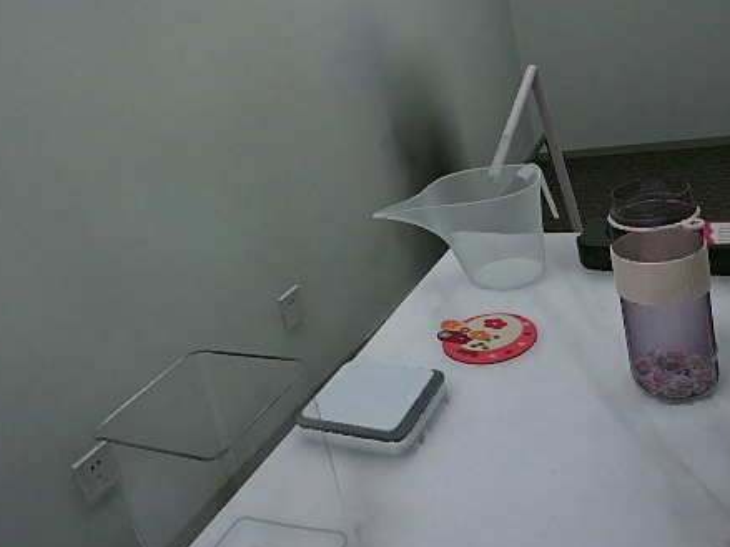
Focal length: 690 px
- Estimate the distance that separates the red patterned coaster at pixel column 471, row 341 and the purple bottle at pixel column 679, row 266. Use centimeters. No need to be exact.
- ~30 cm
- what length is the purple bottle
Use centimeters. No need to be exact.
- ~21 cm
